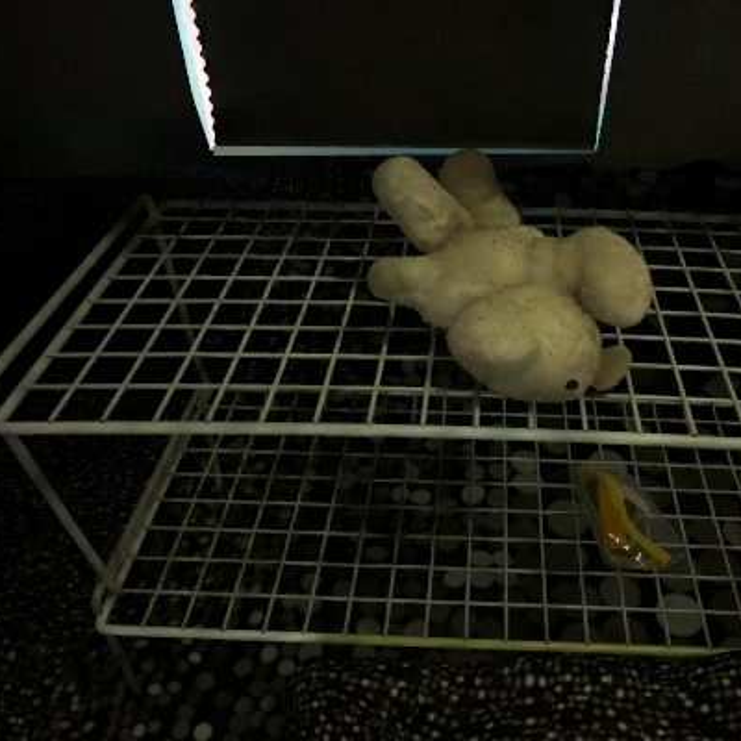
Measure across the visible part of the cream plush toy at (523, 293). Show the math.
Real size ≈ 15.4 cm
Edges: (385, 210), (631, 358)
Size in the image = √((631 − 385)² + (358 − 210)²) = 287 px
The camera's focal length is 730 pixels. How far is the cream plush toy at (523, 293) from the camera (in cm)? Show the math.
Distance = focal length × real size ÷ size in the image = 730 × 15.4 ÷ 287 = 39.2 cm
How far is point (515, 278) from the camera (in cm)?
38.2
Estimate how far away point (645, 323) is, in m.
1.026
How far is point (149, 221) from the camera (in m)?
0.536
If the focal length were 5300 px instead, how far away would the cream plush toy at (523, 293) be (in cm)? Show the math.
Distance = focal length × real size ÷ size in the image = 5300 × 15.4 ÷ 287 = 284.4 cm
